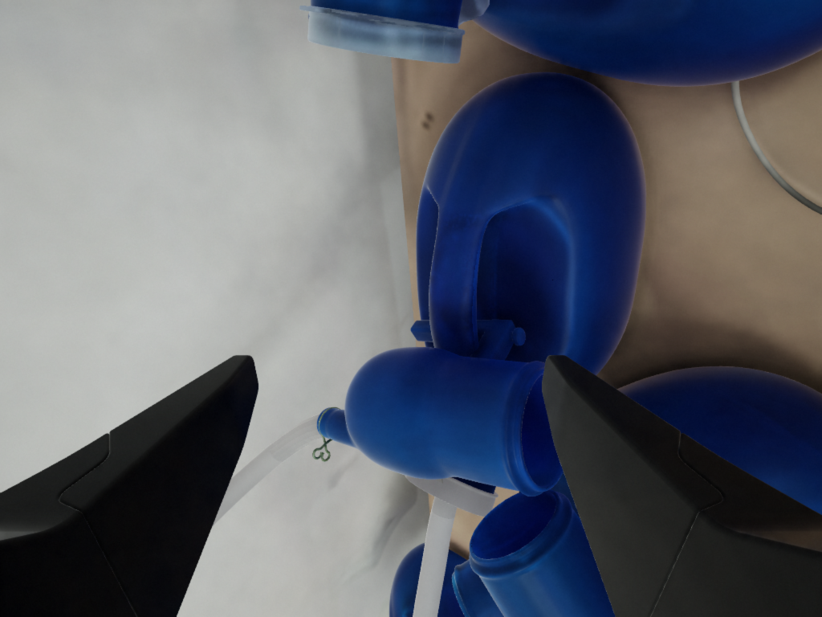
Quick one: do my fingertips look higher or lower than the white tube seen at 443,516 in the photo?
Higher.
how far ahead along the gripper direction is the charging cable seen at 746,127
Approximately 0.167 m.
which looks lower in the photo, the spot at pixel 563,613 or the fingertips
The spot at pixel 563,613.
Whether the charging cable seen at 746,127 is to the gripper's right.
Yes.
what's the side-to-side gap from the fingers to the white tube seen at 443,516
0.024 m to the right.
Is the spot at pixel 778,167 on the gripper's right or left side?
Right.
